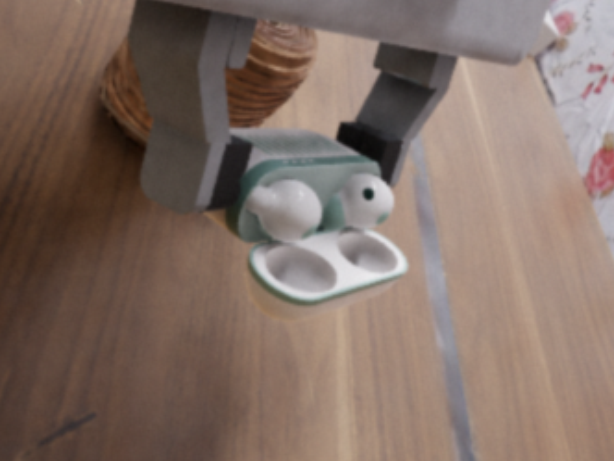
The white earbud at (296, 223) or point (437, 387): which one is nearer the camera? Answer: white earbud at (296, 223)
Point (172, 86) or point (372, 300): which one is nearer the camera? Answer: point (172, 86)
Point (363, 15) or point (85, 271): which one is nearer the camera? Answer: point (363, 15)
